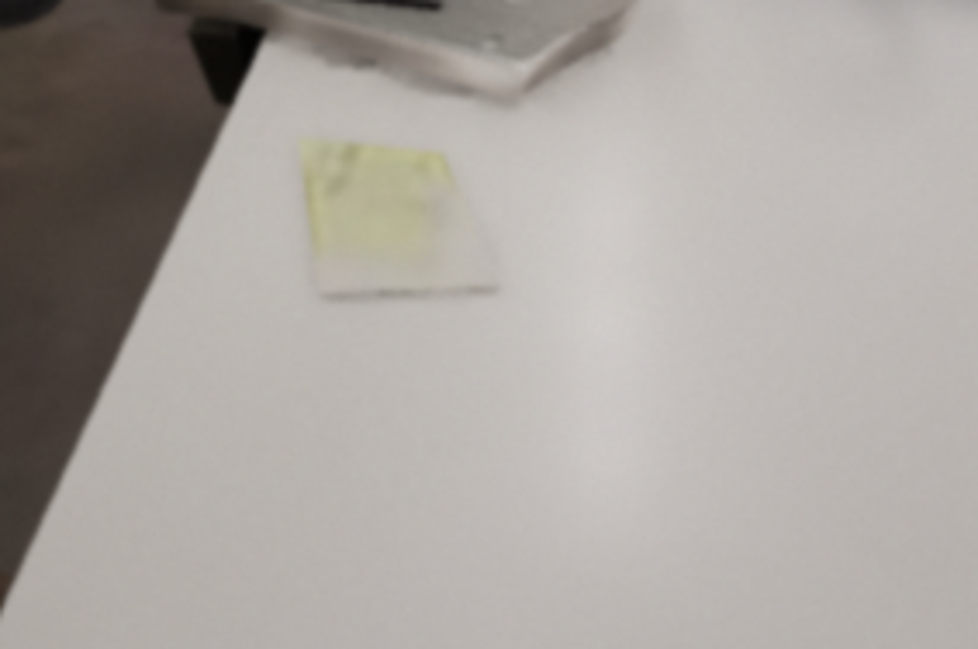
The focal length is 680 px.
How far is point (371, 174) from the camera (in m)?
0.322
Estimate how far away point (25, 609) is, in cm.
21.8
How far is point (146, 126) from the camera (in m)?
1.207
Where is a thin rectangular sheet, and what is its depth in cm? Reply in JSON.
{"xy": [402, 208], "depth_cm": 31.1}
